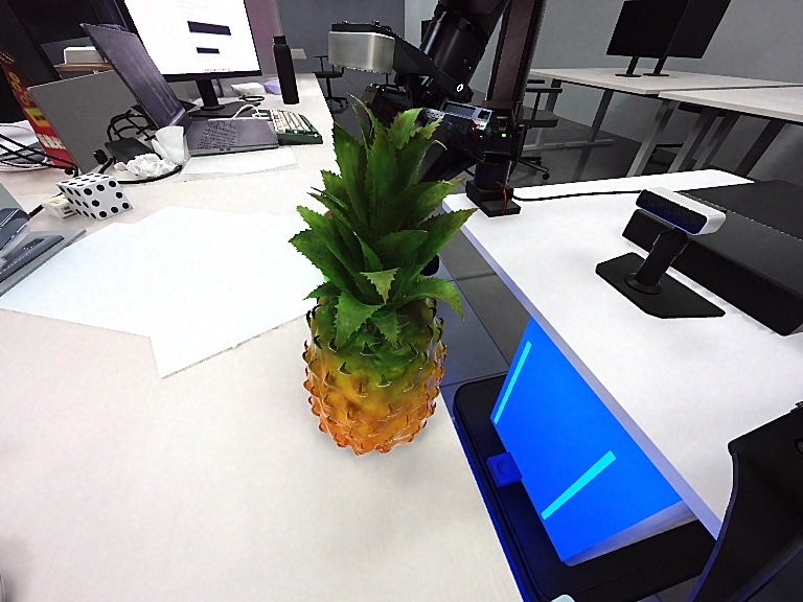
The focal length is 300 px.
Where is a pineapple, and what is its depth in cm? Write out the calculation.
Pixel: (371, 318)
Edge pixels: (353, 450), (398, 113)
Apparent size = sqrt((398 - 353)^2 + (450 - 113)^2) = 340 px
Physical size ≈ 20.0 cm
Distance from the camera = focal length * physical size / apparent size = 300 * 20.0 / 340 = 17.6 cm
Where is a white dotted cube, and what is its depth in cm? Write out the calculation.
Pixel: (92, 203)
Edge pixels: (85, 174), (104, 220)
Apparent size = sqrt((104 - 85)^2 + (220 - 174)^2) = 50 px
Physical size ≈ 8.3 cm
Distance from the camera = focal length * physical size / apparent size = 300 * 8.3 / 50 = 49.8 cm
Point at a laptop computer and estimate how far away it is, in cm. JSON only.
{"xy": [157, 97], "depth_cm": 78.8}
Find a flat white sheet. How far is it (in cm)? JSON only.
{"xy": [271, 159], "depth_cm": 77.4}
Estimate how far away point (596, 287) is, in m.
0.39
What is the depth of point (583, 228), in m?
0.52
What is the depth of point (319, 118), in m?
1.16
